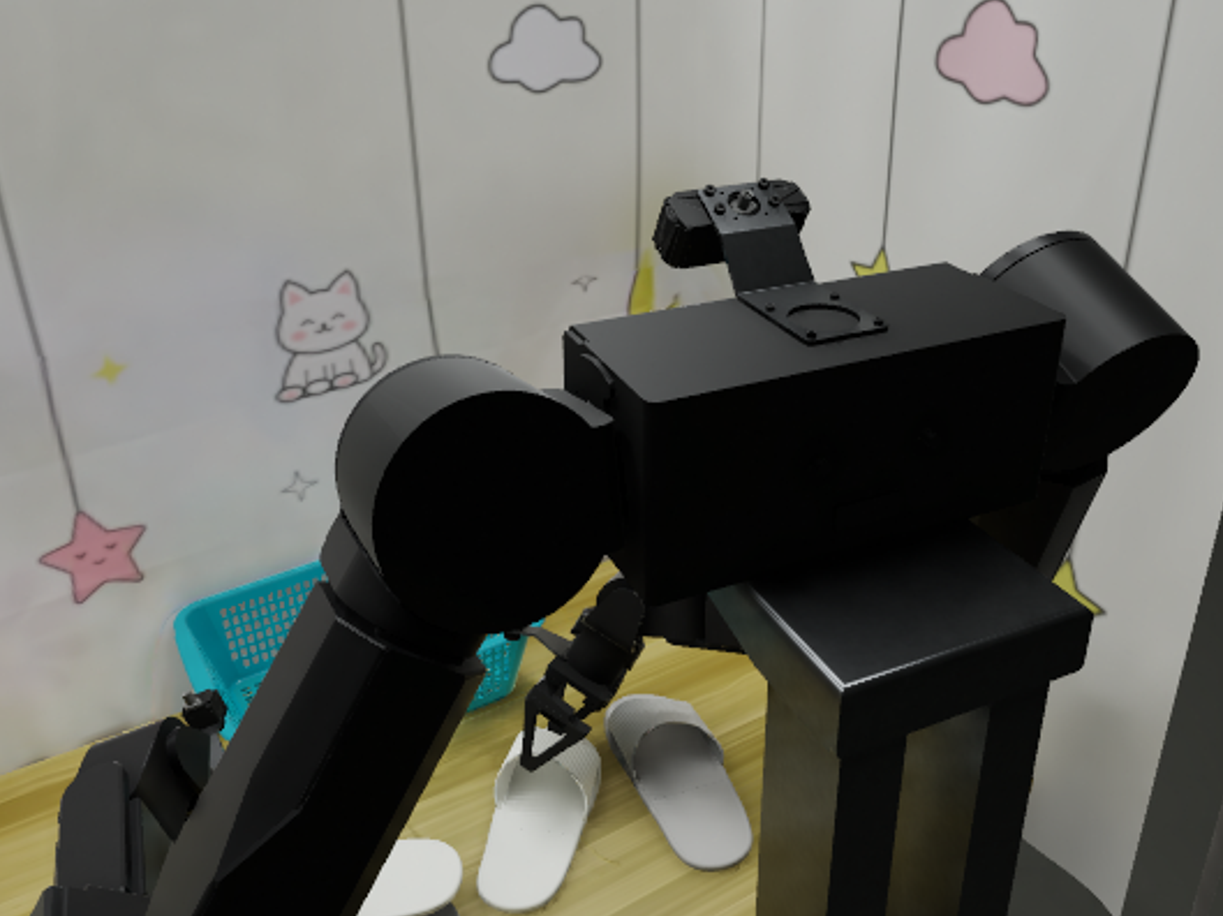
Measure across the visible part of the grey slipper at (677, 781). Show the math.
Physical size ~ 9.9 cm
Endpoints: (644, 802), (723, 754)
Size in pixels = sqrt((723 - 644)**2 + (802 - 754)**2) = 92 px
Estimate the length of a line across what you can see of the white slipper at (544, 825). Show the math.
Physical size ~ 9.0 cm
Endpoints: (492, 815), (582, 832)
Size in pixels = sqrt((582 - 492)**2 + (832 - 815)**2) = 92 px
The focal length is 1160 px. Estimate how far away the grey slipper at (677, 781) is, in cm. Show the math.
Distance = focal length * physical size / size in pixels = 1160 * 9.9 / 92 = 124.8 cm
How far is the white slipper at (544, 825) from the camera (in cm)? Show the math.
Distance = focal length * physical size / size in pixels = 1160 * 9.0 / 92 = 113.5 cm
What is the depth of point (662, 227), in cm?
69.2
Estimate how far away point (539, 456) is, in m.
0.552
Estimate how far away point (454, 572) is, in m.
0.545
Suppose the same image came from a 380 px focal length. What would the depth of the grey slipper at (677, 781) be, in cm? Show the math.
Distance = focal length * physical size / size in pixels = 380 * 9.9 / 92 = 40.9 cm
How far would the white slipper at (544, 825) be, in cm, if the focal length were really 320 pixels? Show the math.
Distance = focal length * physical size / size in pixels = 320 * 9.0 / 92 = 31.3 cm
